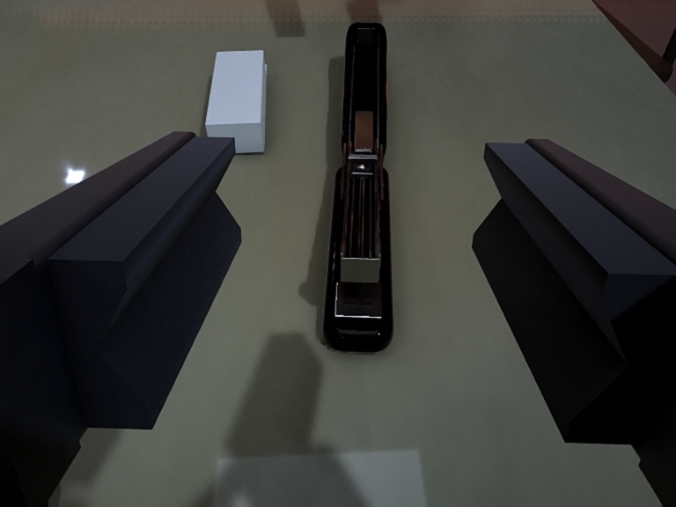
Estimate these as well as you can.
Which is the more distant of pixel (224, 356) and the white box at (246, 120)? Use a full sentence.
Between pixel (224, 356) and the white box at (246, 120), the object deeper in the scene is the white box at (246, 120).
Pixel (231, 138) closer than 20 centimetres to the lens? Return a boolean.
true
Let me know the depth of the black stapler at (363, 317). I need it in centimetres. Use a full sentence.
From the viewpoint of this photo, the black stapler at (363, 317) is 21 centimetres away.
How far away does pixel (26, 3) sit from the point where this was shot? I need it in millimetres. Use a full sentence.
From where the picture was taken, pixel (26, 3) is about 438 millimetres away.
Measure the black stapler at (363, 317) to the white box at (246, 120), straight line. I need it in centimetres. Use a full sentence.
The vector from the black stapler at (363, 317) to the white box at (246, 120) has a length of 14 centimetres.
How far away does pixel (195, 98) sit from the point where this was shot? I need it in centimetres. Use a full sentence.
Relative to the camera, pixel (195, 98) sits at a depth of 34 centimetres.
